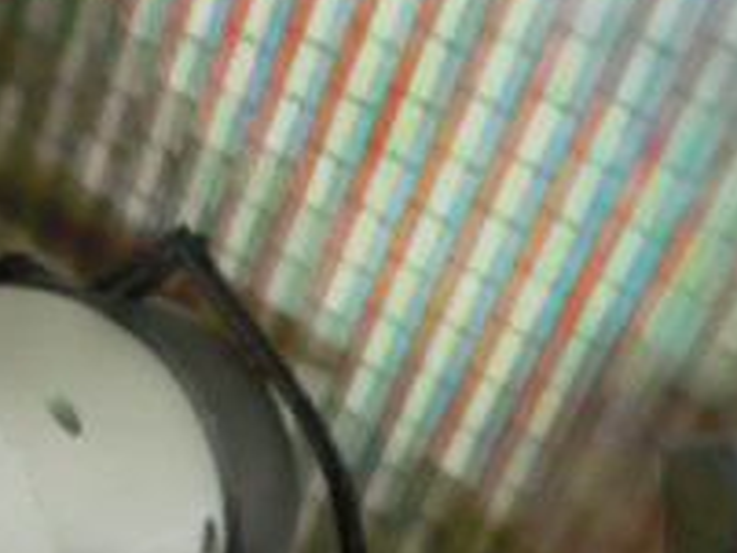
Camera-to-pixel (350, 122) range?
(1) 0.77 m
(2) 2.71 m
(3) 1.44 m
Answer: (3)
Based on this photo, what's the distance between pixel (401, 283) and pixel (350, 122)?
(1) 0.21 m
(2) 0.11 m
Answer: (2)
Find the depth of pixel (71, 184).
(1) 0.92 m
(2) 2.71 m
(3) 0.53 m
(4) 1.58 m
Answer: (4)
